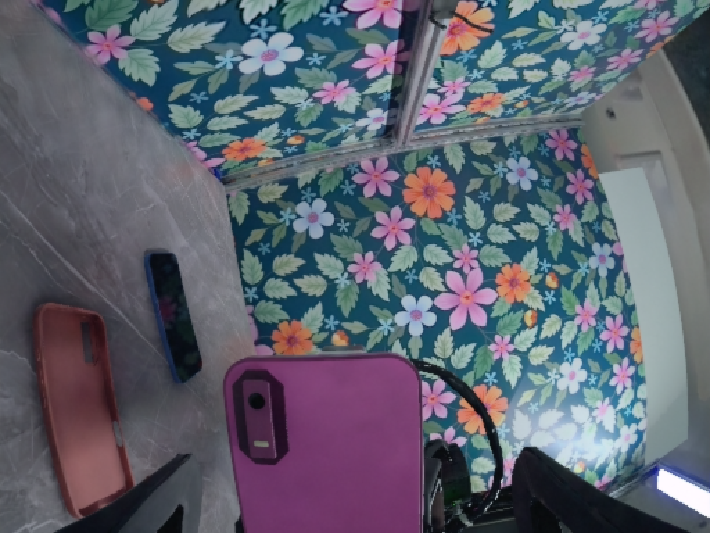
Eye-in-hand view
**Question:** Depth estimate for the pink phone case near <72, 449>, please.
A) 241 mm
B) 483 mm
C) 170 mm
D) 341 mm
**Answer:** C

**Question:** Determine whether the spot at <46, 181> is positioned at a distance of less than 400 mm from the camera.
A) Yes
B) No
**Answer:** A

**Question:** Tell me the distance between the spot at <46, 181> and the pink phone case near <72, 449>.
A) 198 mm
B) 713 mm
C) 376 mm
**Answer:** A

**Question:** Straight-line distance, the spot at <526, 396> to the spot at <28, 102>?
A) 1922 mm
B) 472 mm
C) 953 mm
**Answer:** C

